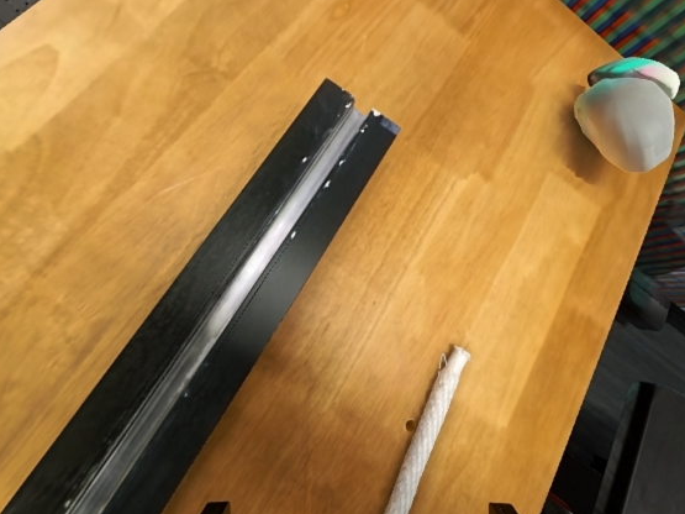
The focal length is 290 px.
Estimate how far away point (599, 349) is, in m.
0.307
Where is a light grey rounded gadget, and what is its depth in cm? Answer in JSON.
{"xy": [612, 120], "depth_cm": 27.8}
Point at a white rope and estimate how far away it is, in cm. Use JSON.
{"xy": [443, 397], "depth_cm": 24.5}
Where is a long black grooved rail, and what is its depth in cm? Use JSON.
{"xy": [194, 335], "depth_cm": 17.6}
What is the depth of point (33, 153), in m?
0.218
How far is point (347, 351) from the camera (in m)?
0.249
